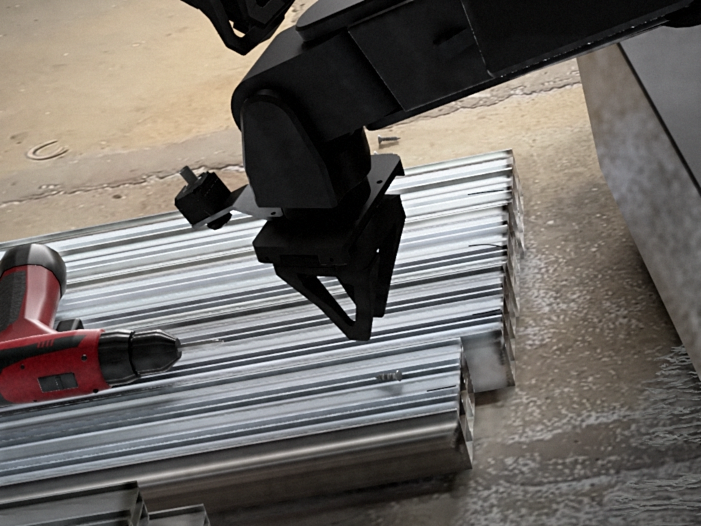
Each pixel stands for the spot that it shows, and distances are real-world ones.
The vector from pixel (3, 481) to pixel (328, 29) has a length of 0.4 metres.
Checking pixel (358, 1) against pixel (83, 366), the farther from the camera turns out to be pixel (83, 366).
Going straight from pixel (303, 388) to pixel (321, 77) covers 0.3 metres.
The estimated depth of pixel (3, 481) from the camera is 1.5 metres.
The vector from pixel (83, 366) to pixel (358, 1) has a length of 0.4 metres.
Comparing pixel (303, 388) with pixel (328, 29), the nearer to the camera is pixel (328, 29).
The range from the camera to pixel (331, 151) is 1.4 metres.
Pixel (321, 77) appears at a camera distance of 1.3 metres.
